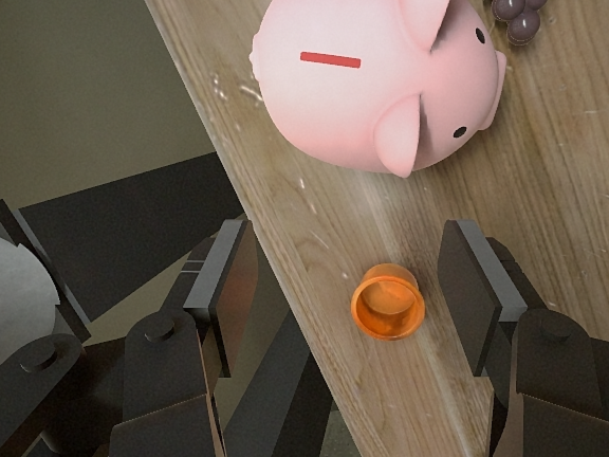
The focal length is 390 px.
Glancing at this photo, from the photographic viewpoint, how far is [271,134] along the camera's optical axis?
0.33 m

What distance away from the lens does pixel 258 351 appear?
4.953ft

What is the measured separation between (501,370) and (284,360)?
35.45 inches

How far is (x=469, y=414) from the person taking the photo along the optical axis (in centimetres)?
36.6

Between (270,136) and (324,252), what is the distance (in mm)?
111

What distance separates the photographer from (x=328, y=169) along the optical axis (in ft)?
1.06

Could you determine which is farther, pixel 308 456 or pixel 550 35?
pixel 308 456

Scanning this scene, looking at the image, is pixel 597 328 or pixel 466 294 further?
pixel 597 328

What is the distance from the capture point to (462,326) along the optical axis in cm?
9.4

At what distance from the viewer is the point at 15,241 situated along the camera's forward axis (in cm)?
41.6

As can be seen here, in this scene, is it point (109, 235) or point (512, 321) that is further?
point (109, 235)

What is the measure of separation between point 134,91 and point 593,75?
1.32 m

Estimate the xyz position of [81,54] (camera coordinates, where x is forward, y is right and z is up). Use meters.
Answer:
(1.293, -0.706, 0.556)

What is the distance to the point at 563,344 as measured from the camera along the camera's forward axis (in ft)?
0.21

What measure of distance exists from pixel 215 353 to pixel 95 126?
1.50 metres

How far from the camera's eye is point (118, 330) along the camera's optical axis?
1644 mm

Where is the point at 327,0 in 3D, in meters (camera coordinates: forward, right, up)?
(0.187, 0.011, 0.110)

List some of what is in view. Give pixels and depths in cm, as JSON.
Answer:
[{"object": "orange cup", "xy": [395, 296], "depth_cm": 34.1}]
